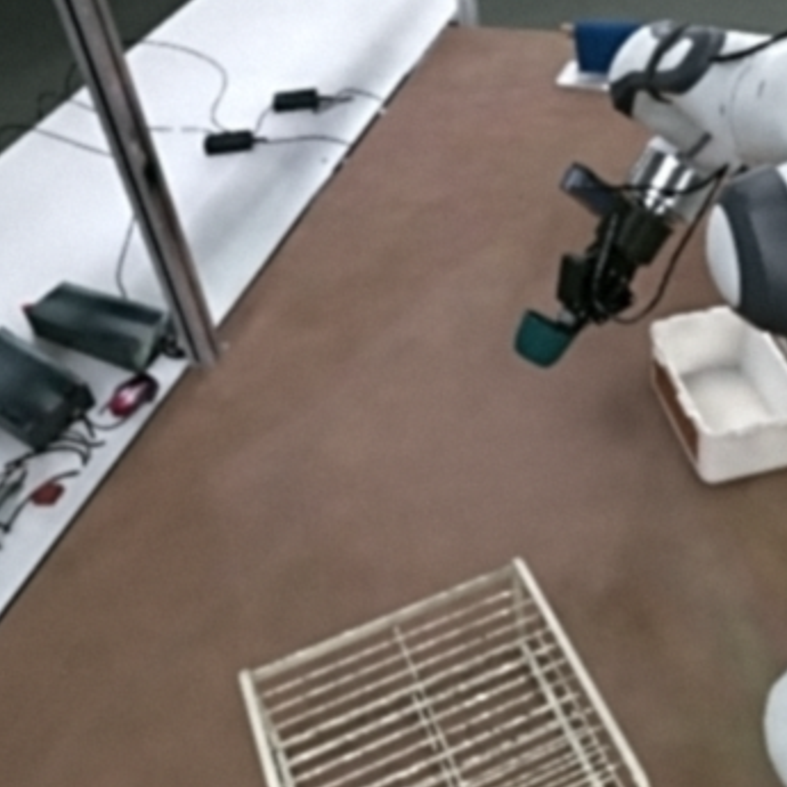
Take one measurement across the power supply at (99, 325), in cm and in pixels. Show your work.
Actual size ≈ 10.8 cm
Edge pixels: (89, 355), (110, 294)
Size in pixels = √((110 - 89)² + (355 - 294)²) = 65 px
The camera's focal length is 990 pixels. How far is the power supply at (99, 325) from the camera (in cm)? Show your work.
Distance from the camera = focal length × actual size / size in pixels = 990 × 10.8 / 65 = 164.5 cm
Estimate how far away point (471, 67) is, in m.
2.21
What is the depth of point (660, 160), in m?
1.06
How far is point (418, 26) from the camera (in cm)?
239.4
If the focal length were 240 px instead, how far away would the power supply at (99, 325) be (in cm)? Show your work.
Distance from the camera = focal length × actual size / size in pixels = 240 × 10.8 / 65 = 39.9 cm
